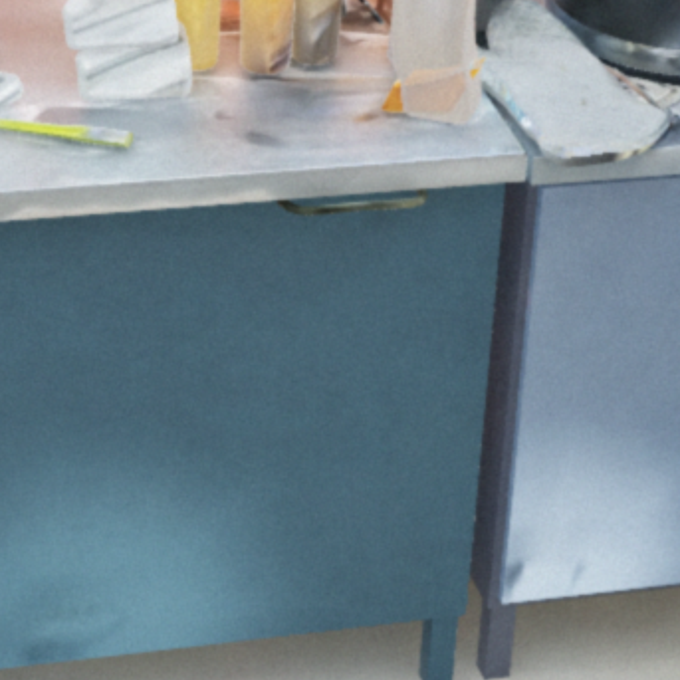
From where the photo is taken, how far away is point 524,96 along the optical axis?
12.029 feet

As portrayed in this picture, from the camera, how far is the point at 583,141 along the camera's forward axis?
3548mm

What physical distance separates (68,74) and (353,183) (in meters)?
0.43

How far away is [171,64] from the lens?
3630 mm

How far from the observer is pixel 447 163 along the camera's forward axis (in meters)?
3.56

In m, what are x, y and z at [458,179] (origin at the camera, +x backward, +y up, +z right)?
(-3.578, 0.198, 0.147)

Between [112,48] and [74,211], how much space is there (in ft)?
0.86

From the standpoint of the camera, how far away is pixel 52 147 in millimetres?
3525

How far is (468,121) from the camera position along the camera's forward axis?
3.65 metres

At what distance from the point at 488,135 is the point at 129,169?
46.1 cm

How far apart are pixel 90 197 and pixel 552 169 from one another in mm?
581

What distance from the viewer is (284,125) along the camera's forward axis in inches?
142.18

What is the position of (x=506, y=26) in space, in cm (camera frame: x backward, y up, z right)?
(-380.0, 41.1, 21.8)

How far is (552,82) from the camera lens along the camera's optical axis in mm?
3683
